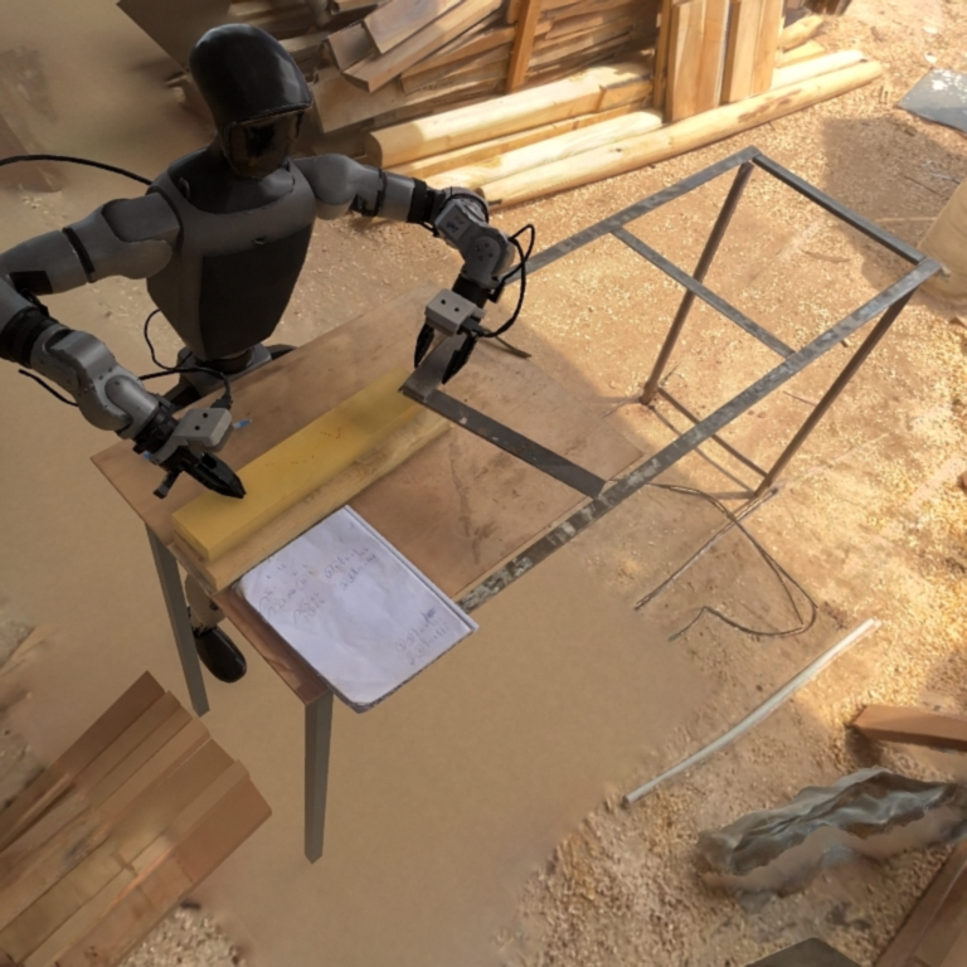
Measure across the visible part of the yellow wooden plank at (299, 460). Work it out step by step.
Actual size ≈ 7.5 cm
Endpoints: (285, 439), (317, 487)
Apparent size = √((317 - 285)² + (487 - 439)²) = 58 px
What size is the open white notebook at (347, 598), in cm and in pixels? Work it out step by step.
Actual size ≈ 23.5 cm
Endpoints: (292, 541), (419, 673)
Apparent size = √((419 - 292)² + (673 - 541)²) = 183 px
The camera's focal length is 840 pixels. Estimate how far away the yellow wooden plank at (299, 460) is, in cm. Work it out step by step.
Depth = focal length · actual size / apparent size = 840 · 7.5 / 58 = 108.6 cm
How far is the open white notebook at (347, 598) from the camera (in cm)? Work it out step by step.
Depth = focal length · actual size / apparent size = 840 · 23.5 / 183 = 107.9 cm
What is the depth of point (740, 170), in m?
1.900
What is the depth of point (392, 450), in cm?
115.1
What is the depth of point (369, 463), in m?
1.130
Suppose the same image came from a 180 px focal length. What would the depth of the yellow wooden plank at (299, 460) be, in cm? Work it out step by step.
Depth = focal length · actual size / apparent size = 180 · 7.5 / 58 = 23.3 cm
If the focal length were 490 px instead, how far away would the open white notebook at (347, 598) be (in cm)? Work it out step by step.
Depth = focal length · actual size / apparent size = 490 · 23.5 / 183 = 62.9 cm
